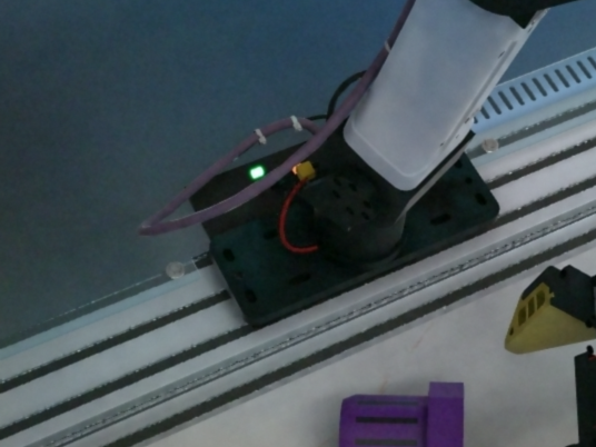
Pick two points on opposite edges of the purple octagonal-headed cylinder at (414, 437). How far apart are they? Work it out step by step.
Actual size ≈ 7.6 cm
Endpoints: (339, 436), (463, 438)
Size in the image = √((463 − 339)² + (438 − 436)²) = 124 px
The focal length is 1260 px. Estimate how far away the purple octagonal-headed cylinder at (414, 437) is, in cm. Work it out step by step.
Distance = focal length × actual size ÷ size in the image = 1260 × 7.6 ÷ 124 = 77.2 cm
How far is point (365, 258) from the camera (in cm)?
85.5
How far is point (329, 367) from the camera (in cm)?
84.2
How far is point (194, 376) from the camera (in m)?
0.83
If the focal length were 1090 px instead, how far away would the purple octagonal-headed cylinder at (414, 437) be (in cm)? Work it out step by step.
Distance = focal length × actual size ÷ size in the image = 1090 × 7.6 ÷ 124 = 66.8 cm
